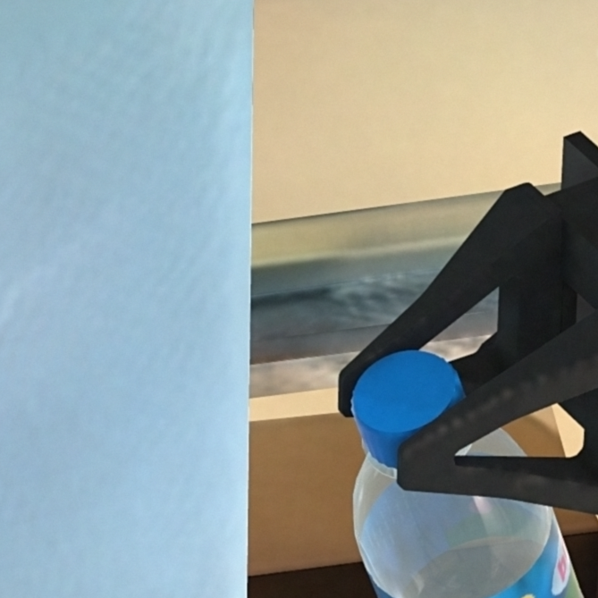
I'm checking: the spot at (206, 401) further than 2 m from the camera?
(A) Yes
(B) No
B

quick q: the spot at (340, 540) farther from cam than the spot at (162, 593)?
(A) Yes
(B) No
A

What is the depth value of the spot at (366, 258)?
(A) 3.1 m
(B) 1.6 m
(C) 0.8 m
B

So how far away from us is the spot at (248, 543) in this picture?
(A) 2.8 m
(B) 1.5 m
(C) 10.0 m
(D) 5.3 m
B

What is the distance between the spot at (340, 497) and the spot at (162, 593), measured point to point?
(A) 0.4 m
(B) 0.6 m
(C) 0.1 m
(D) 0.2 m
B

In the actual world, the spot at (366, 258) is how far from the spot at (206, 401)?
(A) 1.1 m
(B) 1.6 m
(C) 0.7 m
(D) 0.5 m
C

What's the camera's distance to the spot at (468, 327)?
(A) 0.8 m
(B) 1.6 m
(C) 3.2 m
(D) 0.4 m
B

please estimate depth for the spot at (340, 497)
(A) 0.9 m
(B) 0.5 m
(C) 1.5 m
C

